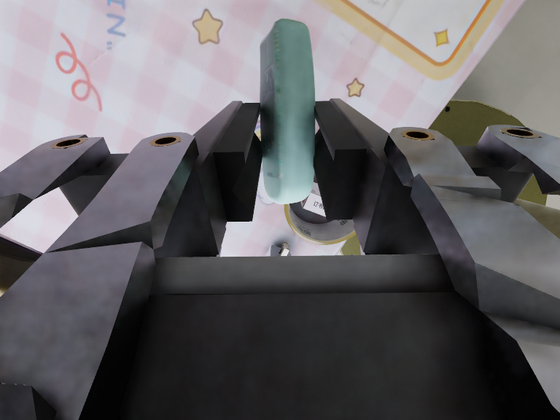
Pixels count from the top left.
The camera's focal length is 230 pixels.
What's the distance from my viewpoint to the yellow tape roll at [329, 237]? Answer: 224 mm.
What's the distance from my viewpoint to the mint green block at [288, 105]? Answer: 86 mm.
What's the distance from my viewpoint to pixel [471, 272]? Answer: 20 mm.
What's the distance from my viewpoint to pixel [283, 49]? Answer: 82 mm.
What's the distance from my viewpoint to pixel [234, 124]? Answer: 74 mm.
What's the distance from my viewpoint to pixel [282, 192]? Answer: 96 mm.
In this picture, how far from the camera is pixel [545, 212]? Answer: 330 mm.
